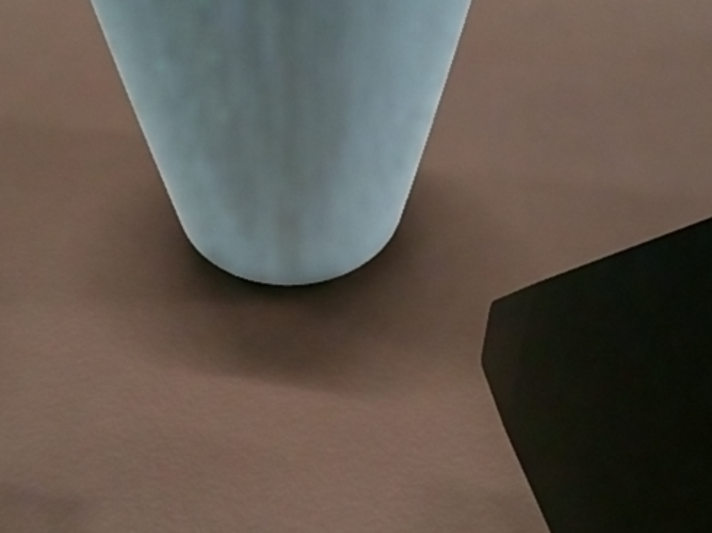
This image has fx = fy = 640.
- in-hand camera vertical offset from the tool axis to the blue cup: up by 0.04 metres
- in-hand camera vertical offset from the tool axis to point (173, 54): up by 0.03 metres
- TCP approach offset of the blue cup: 0.02 metres
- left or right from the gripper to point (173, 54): left
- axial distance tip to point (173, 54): 0.03 metres
